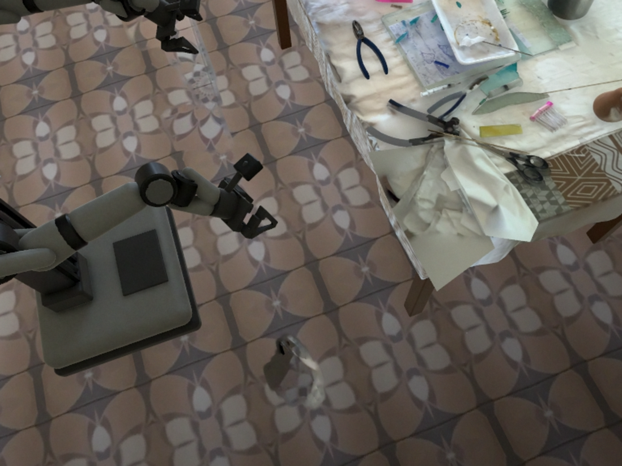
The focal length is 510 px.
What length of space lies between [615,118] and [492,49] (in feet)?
1.056

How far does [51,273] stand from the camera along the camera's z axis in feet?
4.783

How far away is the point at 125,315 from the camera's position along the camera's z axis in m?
1.613

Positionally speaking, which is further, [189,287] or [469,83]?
[189,287]

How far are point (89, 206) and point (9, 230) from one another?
13.3 cm

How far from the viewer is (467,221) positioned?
1.068m

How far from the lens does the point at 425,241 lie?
105.4cm

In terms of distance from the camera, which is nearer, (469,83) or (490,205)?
(490,205)

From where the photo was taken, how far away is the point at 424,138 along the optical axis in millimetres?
1141

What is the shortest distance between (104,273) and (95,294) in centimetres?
7.2

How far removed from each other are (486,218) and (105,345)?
3.930 ft

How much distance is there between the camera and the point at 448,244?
3.437ft

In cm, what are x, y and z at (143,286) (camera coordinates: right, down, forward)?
(-53.6, 17.3, 164.1)

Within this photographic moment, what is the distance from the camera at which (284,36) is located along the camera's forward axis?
223.6 centimetres

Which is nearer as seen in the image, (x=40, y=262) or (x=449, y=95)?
(x=40, y=262)

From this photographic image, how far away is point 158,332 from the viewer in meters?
1.624

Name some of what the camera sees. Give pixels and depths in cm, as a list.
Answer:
- crumpled white cloth (445, 224): 106.2 cm
- white tray (480, 18): 128.9 cm
- yellow strip (492, 132): 115.2 cm
- blue handled nippers (378, 53): 125.2 cm

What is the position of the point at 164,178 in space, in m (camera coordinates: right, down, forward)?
(-0.250, -0.093, 0.872)
